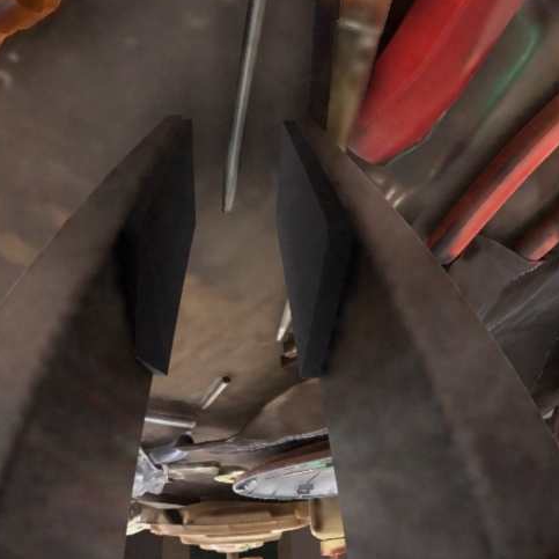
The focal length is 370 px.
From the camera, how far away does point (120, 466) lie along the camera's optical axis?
36 mm

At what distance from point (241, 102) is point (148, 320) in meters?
0.052

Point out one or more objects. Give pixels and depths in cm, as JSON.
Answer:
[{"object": "gold stepped round housing", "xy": [250, 528], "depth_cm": 34.2}, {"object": "red handled pliers", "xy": [504, 181], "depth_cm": 9.7}]

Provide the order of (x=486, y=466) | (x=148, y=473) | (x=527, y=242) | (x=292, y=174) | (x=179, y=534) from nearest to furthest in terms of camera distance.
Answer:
(x=486, y=466)
(x=292, y=174)
(x=527, y=242)
(x=148, y=473)
(x=179, y=534)

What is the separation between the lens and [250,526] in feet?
1.128

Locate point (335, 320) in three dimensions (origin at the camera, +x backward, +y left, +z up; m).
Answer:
(-0.050, -0.008, -0.006)

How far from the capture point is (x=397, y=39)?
68 mm

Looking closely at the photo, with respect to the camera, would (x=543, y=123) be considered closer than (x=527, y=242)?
Yes

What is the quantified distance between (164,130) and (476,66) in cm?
7.1

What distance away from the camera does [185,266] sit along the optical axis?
77mm

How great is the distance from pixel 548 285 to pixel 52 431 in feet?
0.654

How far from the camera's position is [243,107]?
73 millimetres

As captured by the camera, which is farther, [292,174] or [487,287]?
[487,287]

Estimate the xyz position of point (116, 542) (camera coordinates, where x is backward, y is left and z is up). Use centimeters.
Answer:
(-3.1, 1.7, -3.0)

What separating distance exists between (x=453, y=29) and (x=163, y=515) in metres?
0.462

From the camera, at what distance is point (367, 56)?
0.213 feet

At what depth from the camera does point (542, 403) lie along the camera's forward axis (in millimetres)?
304

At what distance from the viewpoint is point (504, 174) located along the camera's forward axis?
0.316ft
